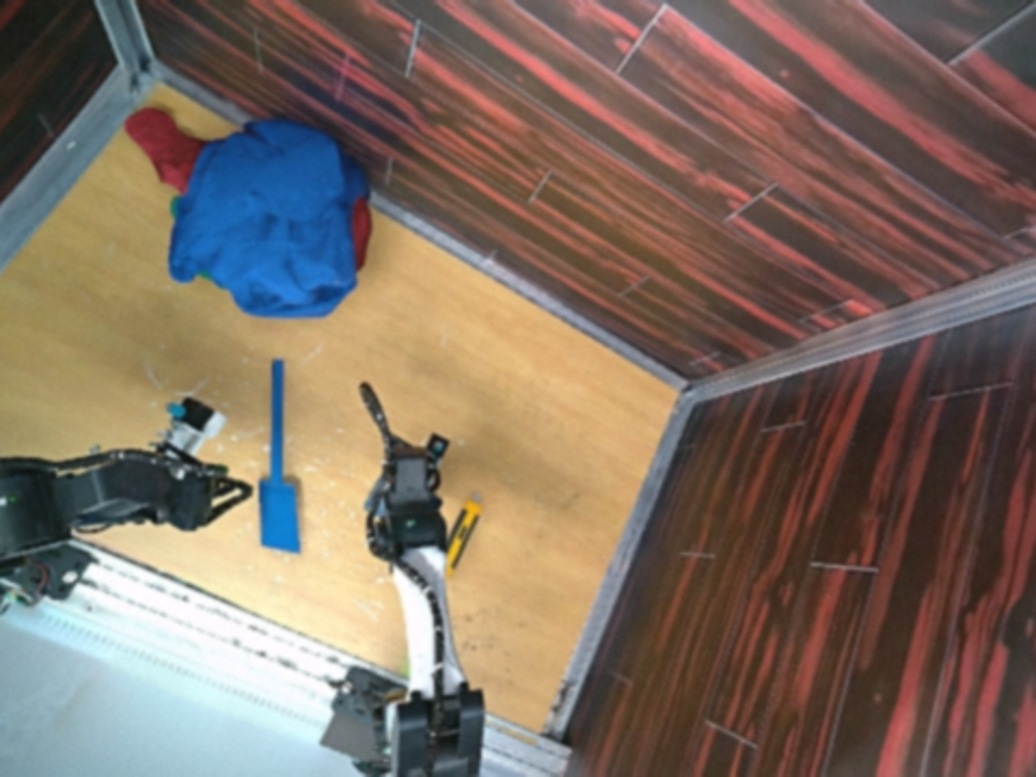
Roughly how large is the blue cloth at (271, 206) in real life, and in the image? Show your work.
Real size ≈ 33.1 cm
Endpoints: (255, 317), (285, 119)
Size in the image = √((285 - 255)² + (317 - 119)²) = 200 px
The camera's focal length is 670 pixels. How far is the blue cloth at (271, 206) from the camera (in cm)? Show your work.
Distance from the camera = focal length · real size / size in the image = 670 · 33.1 / 200 = 110.9 cm
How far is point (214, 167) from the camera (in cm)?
103.0
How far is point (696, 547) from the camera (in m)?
1.119
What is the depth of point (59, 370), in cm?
101.1
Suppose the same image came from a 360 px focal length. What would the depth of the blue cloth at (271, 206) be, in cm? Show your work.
Distance from the camera = focal length · real size / size in the image = 360 · 33.1 / 200 = 59.6 cm
